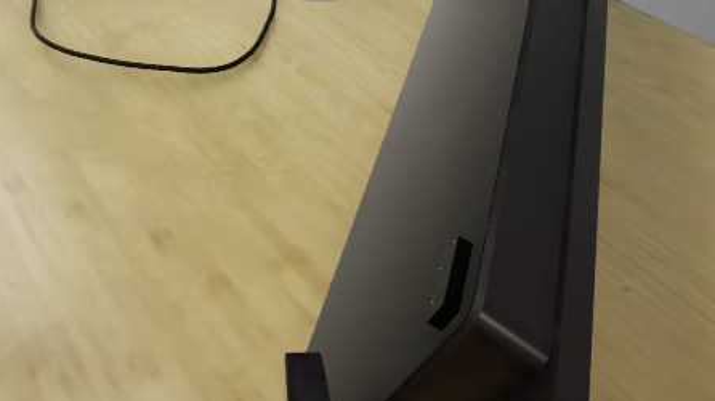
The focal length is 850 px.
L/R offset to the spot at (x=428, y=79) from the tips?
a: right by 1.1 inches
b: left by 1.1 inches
a
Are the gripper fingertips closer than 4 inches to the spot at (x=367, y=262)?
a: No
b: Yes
b
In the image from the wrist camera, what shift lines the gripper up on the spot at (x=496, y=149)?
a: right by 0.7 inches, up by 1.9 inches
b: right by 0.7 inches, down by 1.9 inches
a
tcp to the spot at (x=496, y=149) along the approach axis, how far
0.6 inches
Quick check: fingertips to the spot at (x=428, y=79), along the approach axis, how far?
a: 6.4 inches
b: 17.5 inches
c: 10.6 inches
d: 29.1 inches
a
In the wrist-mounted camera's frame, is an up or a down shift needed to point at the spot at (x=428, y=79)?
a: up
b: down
a
